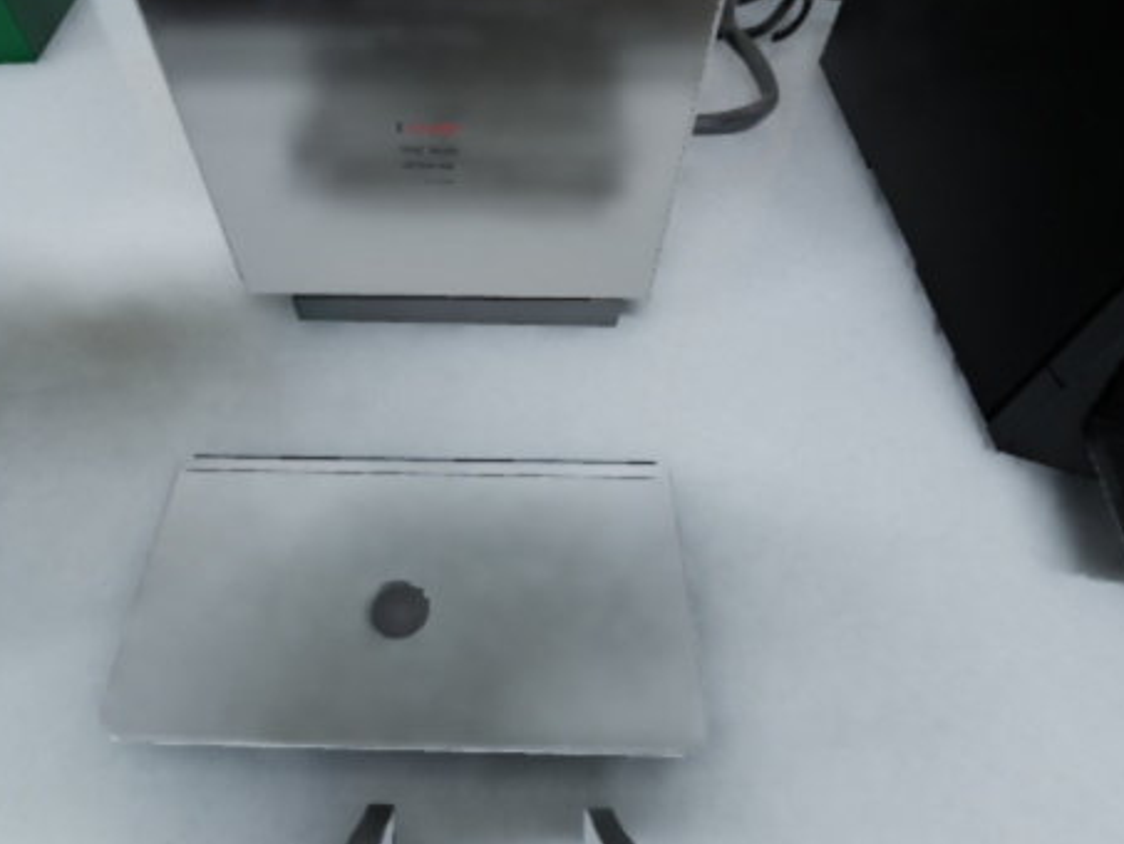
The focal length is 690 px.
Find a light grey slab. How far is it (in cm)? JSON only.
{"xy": [375, 467], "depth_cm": 24.6}
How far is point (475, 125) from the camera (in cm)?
23.8
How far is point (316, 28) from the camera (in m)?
0.214
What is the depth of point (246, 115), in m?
0.238
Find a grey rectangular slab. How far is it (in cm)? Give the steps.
Position in the image: (236, 584)
Endpoints: (136, 604), (689, 613)
Size in the image = √((689 - 136)² + (613 - 604)²) = 553 px
Physical size ≈ 17.4 cm
Distance = focal length · physical size / size in the image = 690 · 17.4 / 553 = 21.7 cm
